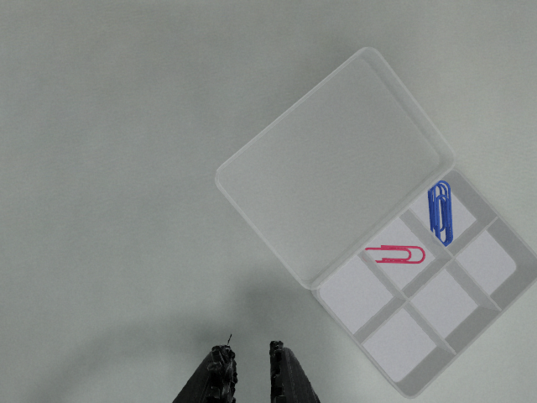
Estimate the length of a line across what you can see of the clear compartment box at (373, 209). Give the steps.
Actual size ≈ 12.0 cm
Opposite edges: (289, 108), (479, 336)
Size in the image = √((479 - 289)² + (336 - 108)²) = 297 px
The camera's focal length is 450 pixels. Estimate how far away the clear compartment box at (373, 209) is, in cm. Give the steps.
Depth = focal length × actual size / size in the image = 450 × 12.0 / 297 = 18.2 cm
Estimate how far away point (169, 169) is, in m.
0.198
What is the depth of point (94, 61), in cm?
20.2
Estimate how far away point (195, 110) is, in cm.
20.1
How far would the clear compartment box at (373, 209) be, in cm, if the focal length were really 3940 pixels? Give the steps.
Depth = focal length × actual size / size in the image = 3940 × 12.0 / 297 = 159.2 cm
